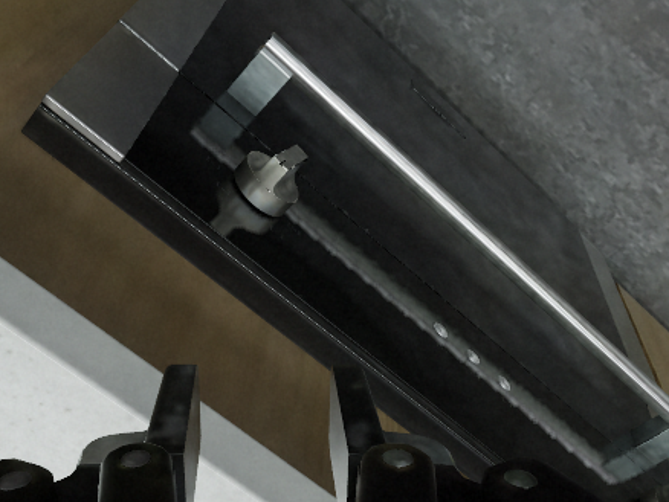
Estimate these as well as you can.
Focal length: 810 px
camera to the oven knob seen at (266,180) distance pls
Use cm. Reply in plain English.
The depth of the oven knob seen at (266,180) is 43.1 cm.
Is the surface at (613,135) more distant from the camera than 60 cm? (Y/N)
Y
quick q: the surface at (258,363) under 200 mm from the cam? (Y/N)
N
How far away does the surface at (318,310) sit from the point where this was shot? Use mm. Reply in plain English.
The surface at (318,310) sits 417 mm from the camera.
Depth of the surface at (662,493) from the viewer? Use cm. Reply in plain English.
The surface at (662,493) lies at roughly 56.6 cm from the camera.
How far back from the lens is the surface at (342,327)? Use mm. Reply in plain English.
Looking through the camera, the surface at (342,327) is about 424 mm away.
